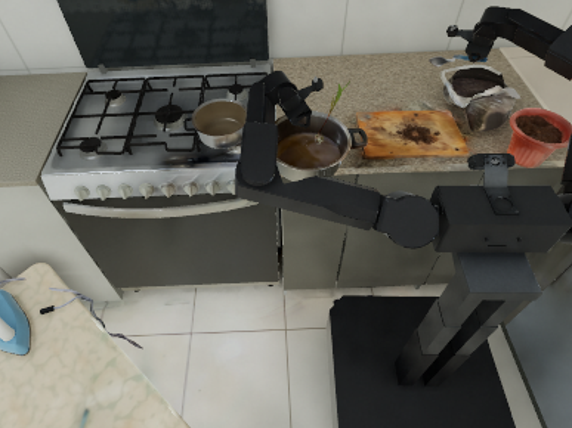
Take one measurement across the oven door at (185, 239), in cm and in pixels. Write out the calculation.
Real size ≈ 74.8 cm
Opposite edges: (84, 244), (276, 236)
Size in the image = √((276 − 84)² + (244 − 236)²) = 192 px
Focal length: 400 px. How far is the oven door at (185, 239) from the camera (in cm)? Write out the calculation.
Depth = focal length × real size / size in the image = 400 × 74.8 / 192 = 155.8 cm
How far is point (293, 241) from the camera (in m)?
1.572
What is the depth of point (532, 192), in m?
0.914
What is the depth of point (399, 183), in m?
1.328
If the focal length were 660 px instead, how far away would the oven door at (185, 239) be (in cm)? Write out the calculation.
Depth = focal length × real size / size in the image = 660 × 74.8 / 192 = 257.1 cm
